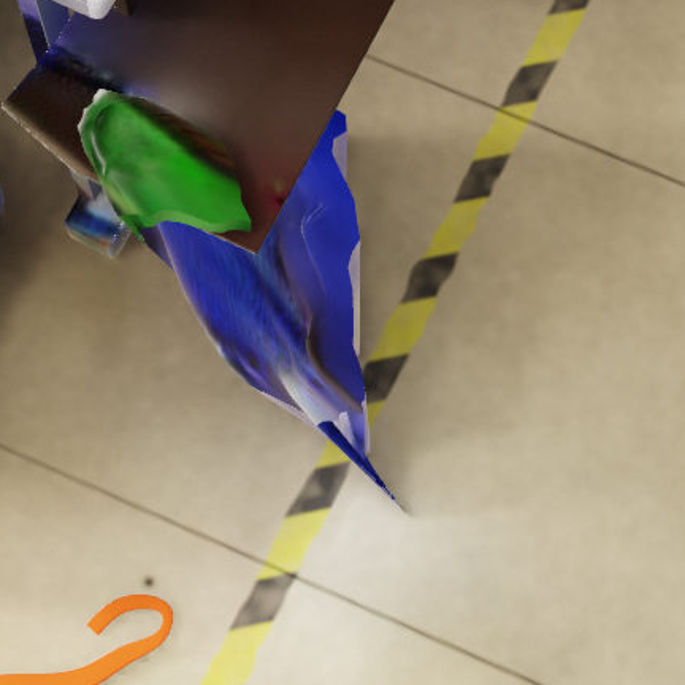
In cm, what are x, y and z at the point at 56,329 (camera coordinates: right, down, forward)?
(-42.5, -2.0, 246.4)

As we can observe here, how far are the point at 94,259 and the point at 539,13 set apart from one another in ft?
2.655

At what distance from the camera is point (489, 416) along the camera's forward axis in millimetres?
2441

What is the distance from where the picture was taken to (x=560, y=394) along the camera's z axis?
2.455 meters

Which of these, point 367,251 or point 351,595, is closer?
point 351,595

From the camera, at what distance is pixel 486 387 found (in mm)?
2455

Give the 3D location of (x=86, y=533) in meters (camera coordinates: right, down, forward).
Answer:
(-0.365, 0.273, 2.368)

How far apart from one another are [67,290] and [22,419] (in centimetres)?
20.7

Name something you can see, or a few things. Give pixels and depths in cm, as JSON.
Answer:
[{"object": "green bag", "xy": [160, 179], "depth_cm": 180.0}]

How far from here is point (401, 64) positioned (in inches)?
103.12

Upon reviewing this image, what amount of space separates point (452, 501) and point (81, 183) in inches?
27.85

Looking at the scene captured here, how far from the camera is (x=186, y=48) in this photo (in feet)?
6.240

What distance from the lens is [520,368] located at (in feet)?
8.090

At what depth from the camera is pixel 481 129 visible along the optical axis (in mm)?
2588

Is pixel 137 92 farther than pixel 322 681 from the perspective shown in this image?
No

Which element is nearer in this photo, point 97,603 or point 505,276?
point 97,603

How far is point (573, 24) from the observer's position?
2.650 m

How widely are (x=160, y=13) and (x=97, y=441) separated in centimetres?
73.5
